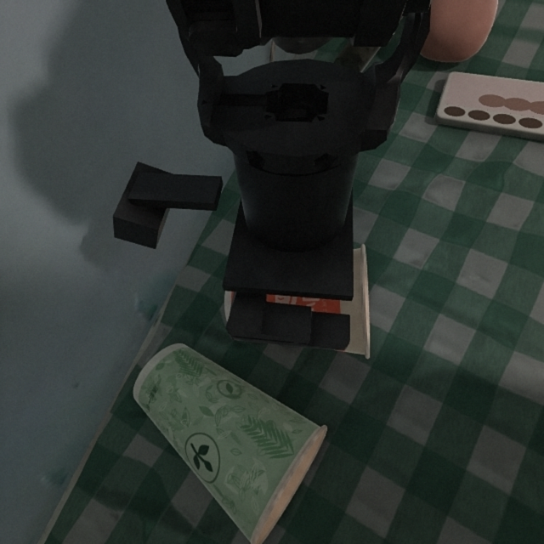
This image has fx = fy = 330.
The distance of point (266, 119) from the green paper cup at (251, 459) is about 19 cm.
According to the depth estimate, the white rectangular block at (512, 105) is 35 cm from the camera.
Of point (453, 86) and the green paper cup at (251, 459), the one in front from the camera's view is the green paper cup at (251, 459).
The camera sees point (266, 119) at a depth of 13 cm.
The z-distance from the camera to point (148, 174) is 19 cm.
